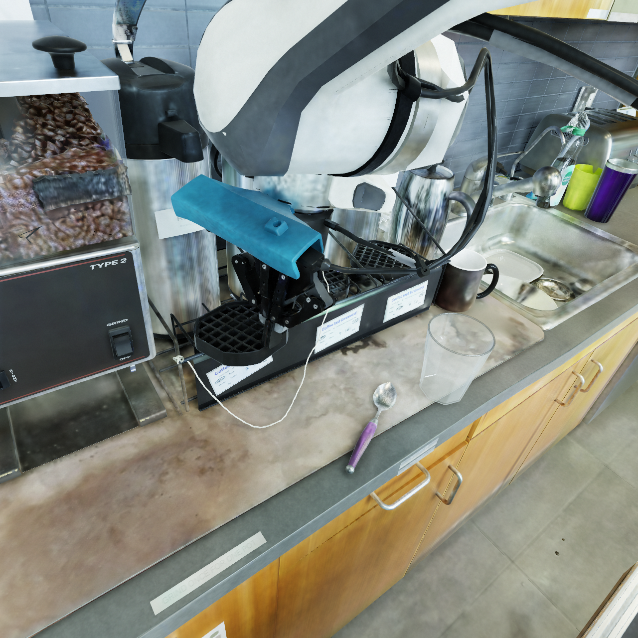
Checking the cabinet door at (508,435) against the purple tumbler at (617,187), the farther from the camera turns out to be the purple tumbler.
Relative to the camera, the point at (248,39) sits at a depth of 22 cm.
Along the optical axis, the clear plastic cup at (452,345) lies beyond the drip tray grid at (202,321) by 13 cm.
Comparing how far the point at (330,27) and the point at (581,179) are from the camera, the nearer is the point at (330,27).
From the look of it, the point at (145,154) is 54 cm from the camera.
